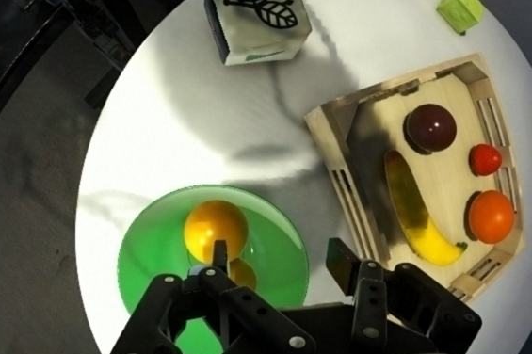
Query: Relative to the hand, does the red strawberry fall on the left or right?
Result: right
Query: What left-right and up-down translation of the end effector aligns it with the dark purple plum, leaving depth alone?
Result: right: 175 millimetres and up: 98 millimetres
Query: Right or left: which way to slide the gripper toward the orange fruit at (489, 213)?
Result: right
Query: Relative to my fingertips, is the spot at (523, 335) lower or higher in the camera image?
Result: lower
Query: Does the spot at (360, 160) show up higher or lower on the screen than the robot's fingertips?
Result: higher
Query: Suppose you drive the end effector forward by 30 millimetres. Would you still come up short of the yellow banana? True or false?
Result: true
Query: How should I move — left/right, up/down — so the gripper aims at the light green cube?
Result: right: 302 millimetres and up: 283 millimetres
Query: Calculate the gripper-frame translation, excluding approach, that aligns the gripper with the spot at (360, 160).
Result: right: 114 millimetres and up: 46 millimetres
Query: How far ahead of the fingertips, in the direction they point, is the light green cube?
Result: 133 millimetres
